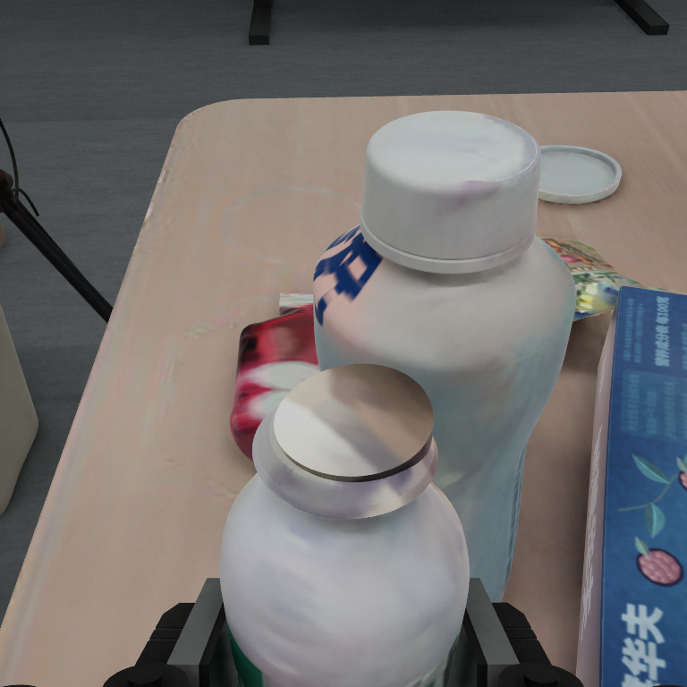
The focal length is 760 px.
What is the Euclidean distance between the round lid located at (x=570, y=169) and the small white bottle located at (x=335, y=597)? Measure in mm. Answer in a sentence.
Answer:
A straight line from the round lid located at (x=570, y=169) to the small white bottle located at (x=335, y=597) would be 459 mm long.
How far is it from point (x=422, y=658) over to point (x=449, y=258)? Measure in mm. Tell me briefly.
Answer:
The estimated distance from point (x=449, y=258) to point (x=422, y=658) is 85 mm.
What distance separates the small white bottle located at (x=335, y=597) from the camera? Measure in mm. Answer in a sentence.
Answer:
The estimated depth of the small white bottle located at (x=335, y=597) from the camera is 108 mm.
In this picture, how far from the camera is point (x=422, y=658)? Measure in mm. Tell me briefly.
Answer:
Point (x=422, y=658) sits 115 mm from the camera.
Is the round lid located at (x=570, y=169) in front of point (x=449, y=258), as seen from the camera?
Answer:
No.
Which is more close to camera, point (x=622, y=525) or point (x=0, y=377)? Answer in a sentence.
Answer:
Comparing how far point (x=622, y=525) and point (x=0, y=377) are from the camera, the nearer is point (x=622, y=525).
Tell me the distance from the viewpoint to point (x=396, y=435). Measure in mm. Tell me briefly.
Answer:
Point (x=396, y=435) sits 108 mm from the camera.
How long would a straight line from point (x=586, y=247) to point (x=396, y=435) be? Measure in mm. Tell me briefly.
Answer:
The Euclidean distance from point (x=586, y=247) to point (x=396, y=435) measures 314 mm.
